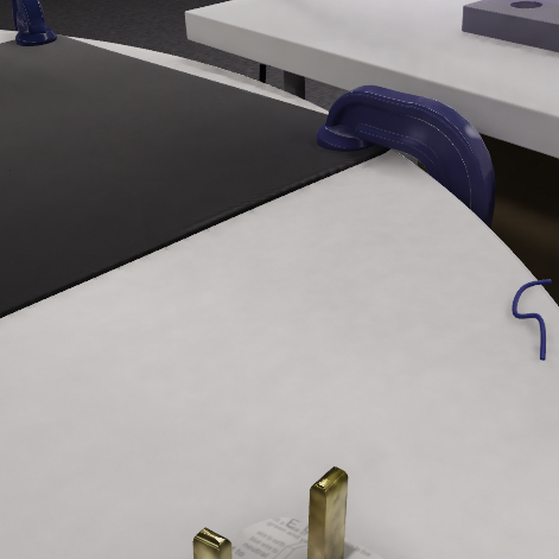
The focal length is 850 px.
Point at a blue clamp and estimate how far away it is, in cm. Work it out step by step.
Pixel: (402, 129)
Edge pixels: (334, 102), (494, 179)
Apparent size = √((494 - 334)² + (179 - 102)²) = 178 px
True size ≈ 8.5 cm
Distance from the camera = focal length · true size / apparent size = 850 · 8.5 / 178 = 40.6 cm
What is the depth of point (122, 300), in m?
0.31
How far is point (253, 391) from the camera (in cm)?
25.8
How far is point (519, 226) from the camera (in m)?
0.61
